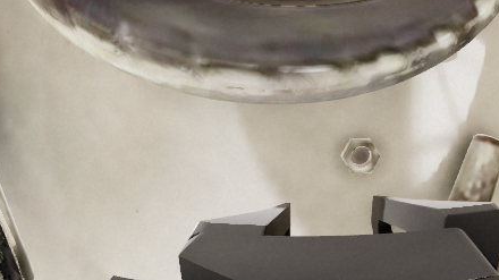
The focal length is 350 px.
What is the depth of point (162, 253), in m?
0.196
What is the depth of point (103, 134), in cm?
19.3
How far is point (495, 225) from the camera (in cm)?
8.0
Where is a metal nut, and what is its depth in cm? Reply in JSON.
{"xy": [363, 169], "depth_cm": 18.4}
